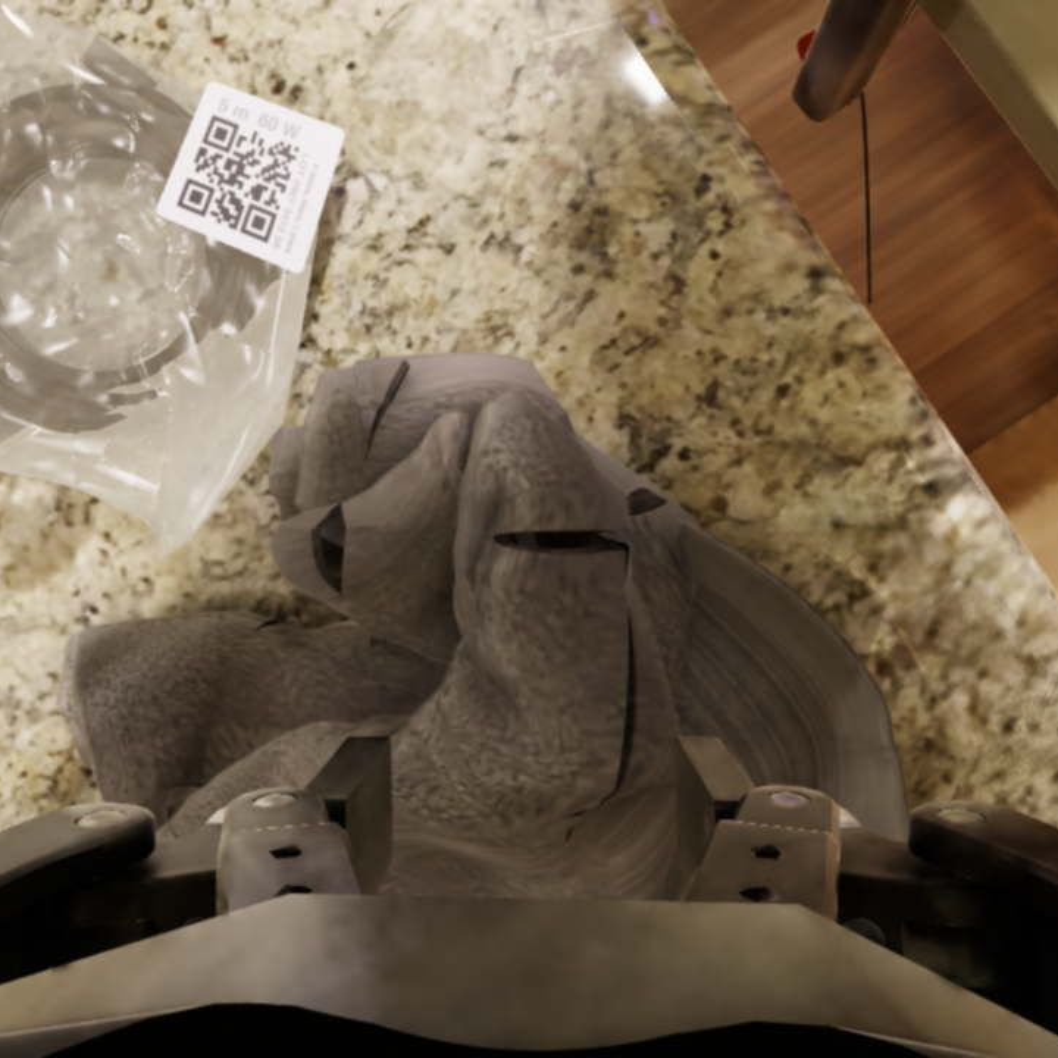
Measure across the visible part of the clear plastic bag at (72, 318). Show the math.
Real size ≈ 15.3 cm
Edges: (20, 475), (156, 70)
Size in the image = √((156 − 20)² + (475 − 70)²) = 427 px
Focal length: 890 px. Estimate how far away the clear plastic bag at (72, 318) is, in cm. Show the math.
Depth = focal length × real size ÷ size in the image = 890 × 15.3 ÷ 427 = 31.9 cm
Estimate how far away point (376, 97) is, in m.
0.334
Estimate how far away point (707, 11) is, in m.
1.175
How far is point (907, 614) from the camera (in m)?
0.331
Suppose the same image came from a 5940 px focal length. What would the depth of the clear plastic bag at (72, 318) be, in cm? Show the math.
Depth = focal length × real size ÷ size in the image = 5940 × 15.3 ÷ 427 = 212.8 cm
